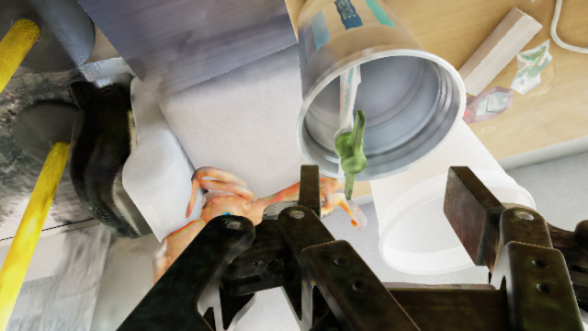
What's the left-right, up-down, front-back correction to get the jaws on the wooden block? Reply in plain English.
It's 12.8 cm right, 2.7 cm up and 20.2 cm forward.
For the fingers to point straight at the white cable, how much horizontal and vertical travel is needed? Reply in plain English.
Move the gripper 17.2 cm right and 5.7 cm up.
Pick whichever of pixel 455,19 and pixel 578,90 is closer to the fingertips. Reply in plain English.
Looks like pixel 455,19.
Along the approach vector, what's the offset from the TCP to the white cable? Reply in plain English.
Roughly 20.9 cm ahead of the tips.
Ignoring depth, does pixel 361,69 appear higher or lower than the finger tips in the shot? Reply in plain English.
Pixel 361,69 is higher in the shot.
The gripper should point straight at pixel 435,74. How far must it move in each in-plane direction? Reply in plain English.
Needs 4.6 cm right and 2.6 cm up to point at pixel 435,74.
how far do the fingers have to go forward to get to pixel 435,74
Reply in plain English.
9.9 cm forward.
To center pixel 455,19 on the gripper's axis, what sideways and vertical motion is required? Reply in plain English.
The alignment correction needed for pixel 455,19 in the tool frame is 8.8 cm right and 5.0 cm up.
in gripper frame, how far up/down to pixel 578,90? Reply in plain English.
For the arm to point straight at pixel 578,90, its up/down shift in the gripper's own frame is 2.0 cm down.
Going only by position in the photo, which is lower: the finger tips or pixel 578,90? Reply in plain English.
The finger tips are lower in the photo.
